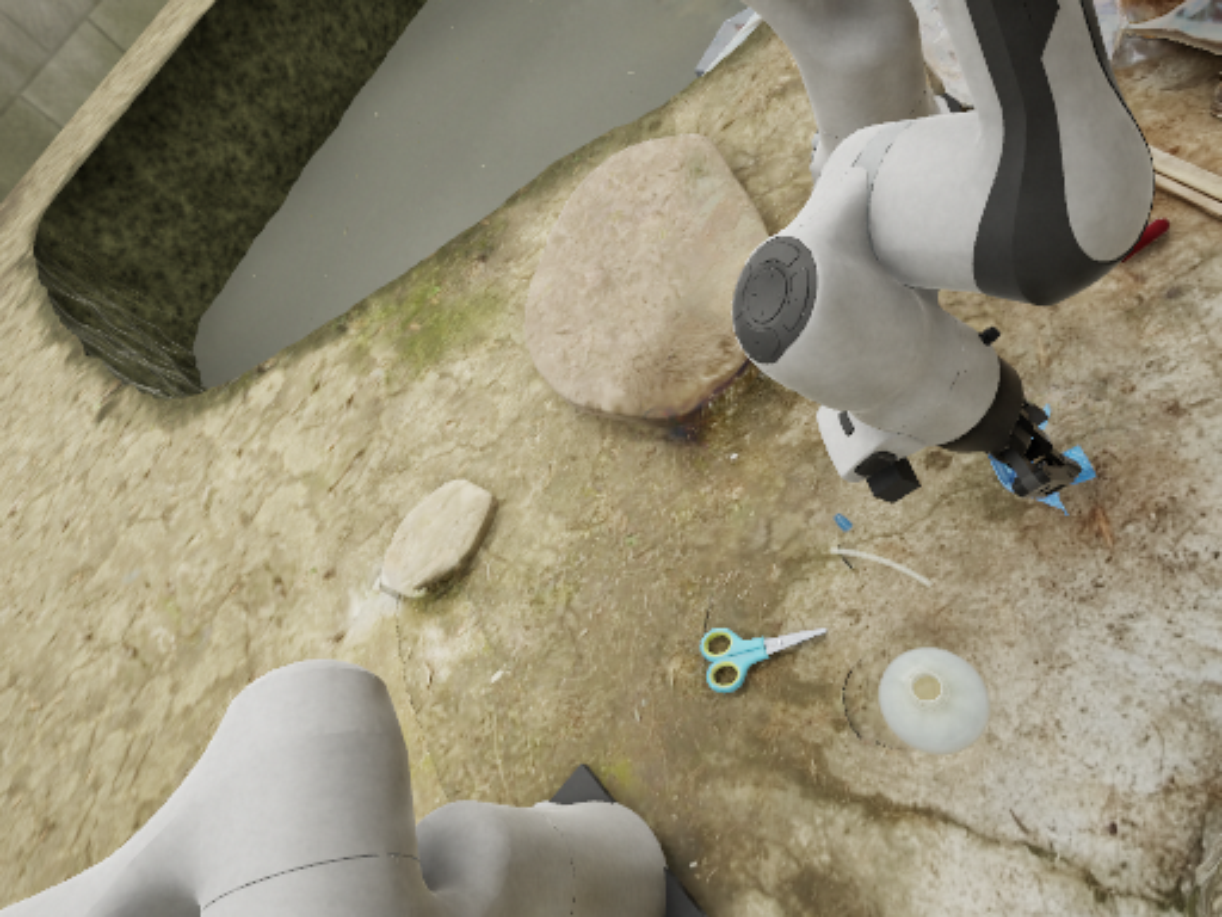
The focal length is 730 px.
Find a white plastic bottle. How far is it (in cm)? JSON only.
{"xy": [934, 710], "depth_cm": 54.6}
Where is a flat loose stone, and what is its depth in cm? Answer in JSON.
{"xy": [464, 526], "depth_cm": 89.9}
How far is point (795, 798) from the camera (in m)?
0.626
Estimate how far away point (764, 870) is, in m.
0.612
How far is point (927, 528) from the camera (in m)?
0.680
